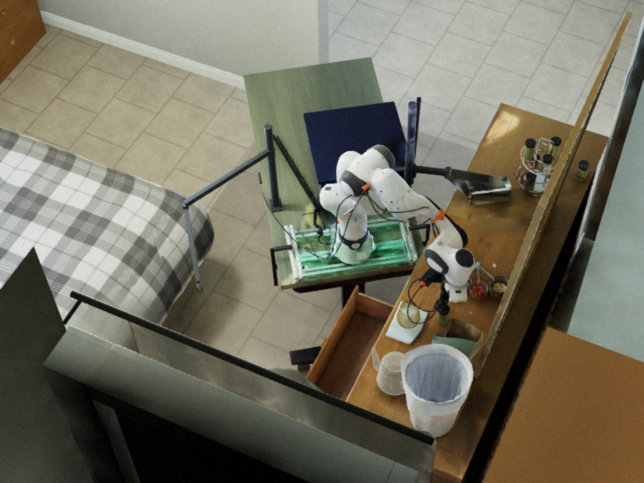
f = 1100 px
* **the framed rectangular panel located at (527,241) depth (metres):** 3.34
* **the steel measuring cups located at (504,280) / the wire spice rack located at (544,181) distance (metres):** 0.53
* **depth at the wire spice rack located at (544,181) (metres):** 4.58
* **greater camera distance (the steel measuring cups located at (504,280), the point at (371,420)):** steel measuring cups located at (504,280)
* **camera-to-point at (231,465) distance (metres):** 2.86
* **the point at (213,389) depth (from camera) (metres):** 2.71
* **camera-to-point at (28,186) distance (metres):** 4.82
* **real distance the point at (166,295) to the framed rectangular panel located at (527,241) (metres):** 1.93
